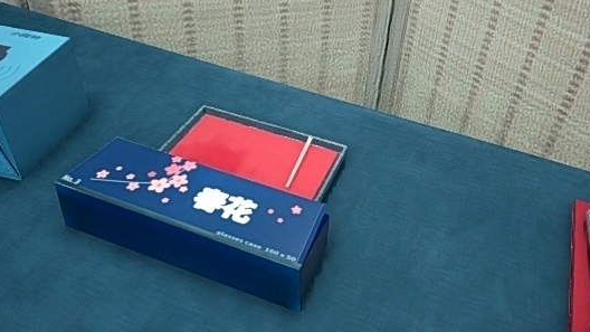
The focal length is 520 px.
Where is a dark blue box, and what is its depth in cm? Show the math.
Location: (198, 210)
Endpoints: (72, 169), (319, 261)
Size in pixels = √((319 − 72)² + (261 − 169)²) = 264 px
Actual size ≈ 16.6 cm
Depth = focal length × actual size / size in pixels = 520 × 16.6 / 264 = 32.7 cm
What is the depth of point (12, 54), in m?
0.36
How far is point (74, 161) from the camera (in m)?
0.39
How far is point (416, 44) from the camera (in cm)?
80.1
